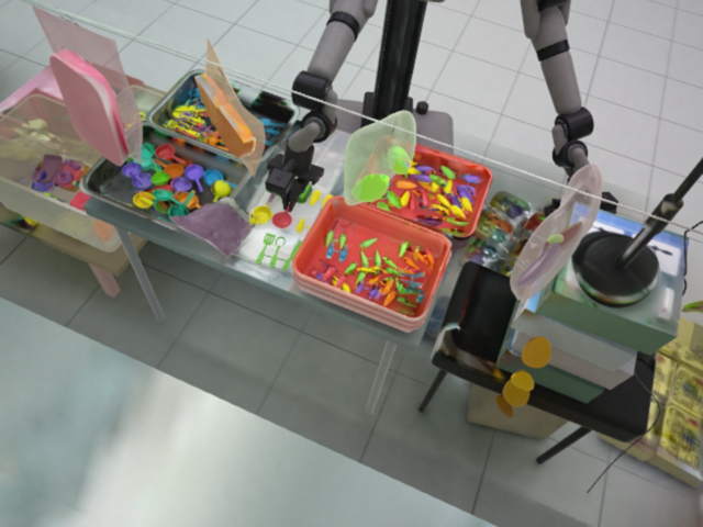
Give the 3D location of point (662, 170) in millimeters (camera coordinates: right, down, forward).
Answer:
(1182, -352, 2080)

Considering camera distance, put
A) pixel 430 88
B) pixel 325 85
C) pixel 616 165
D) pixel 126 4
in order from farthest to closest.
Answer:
pixel 126 4 → pixel 430 88 → pixel 616 165 → pixel 325 85

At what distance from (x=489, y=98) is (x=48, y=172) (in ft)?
5.343

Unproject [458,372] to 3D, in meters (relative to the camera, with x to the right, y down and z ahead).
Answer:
(0.227, 0.231, 1.160)

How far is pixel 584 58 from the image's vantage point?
2.436 m

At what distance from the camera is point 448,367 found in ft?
3.805

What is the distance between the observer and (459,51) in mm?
2393

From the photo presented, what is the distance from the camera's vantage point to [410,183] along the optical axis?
1180 mm

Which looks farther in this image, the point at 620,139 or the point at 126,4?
the point at 126,4

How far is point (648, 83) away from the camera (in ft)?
7.781

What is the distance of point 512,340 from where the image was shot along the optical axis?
1.064 metres

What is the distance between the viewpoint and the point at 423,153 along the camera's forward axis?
1.200 metres

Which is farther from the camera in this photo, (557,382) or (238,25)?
(238,25)

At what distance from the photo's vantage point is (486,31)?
2.491m

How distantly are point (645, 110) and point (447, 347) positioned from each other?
172.7cm

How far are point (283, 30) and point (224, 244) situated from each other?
5.353ft

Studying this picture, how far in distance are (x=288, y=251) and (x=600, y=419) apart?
0.704 metres
